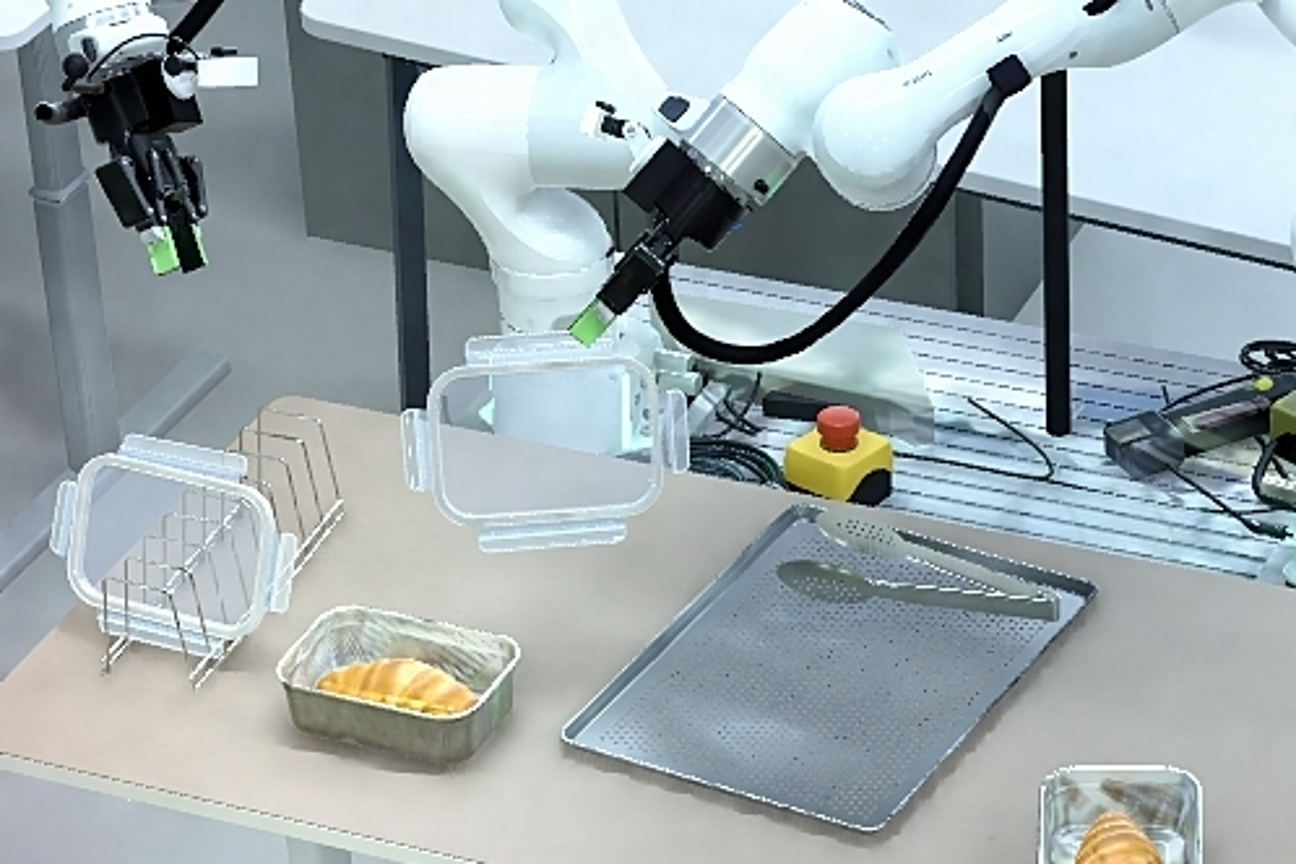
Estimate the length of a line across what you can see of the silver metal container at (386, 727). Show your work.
True size ≈ 19.8 cm
Edges: (281, 658), (510, 707)
Size in pixels = √((510 − 281)² + (707 − 658)²) = 234 px
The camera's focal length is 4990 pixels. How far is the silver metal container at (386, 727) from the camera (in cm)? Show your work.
Depth = focal length × true size ÷ size in pixels = 4990 × 19.8 ÷ 234 = 422.2 cm
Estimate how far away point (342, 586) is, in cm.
438.2
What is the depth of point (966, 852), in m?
4.022
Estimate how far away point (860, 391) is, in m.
4.816
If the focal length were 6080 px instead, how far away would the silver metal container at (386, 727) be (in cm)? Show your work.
Depth = focal length × true size ÷ size in pixels = 6080 × 19.8 ÷ 234 = 514.5 cm
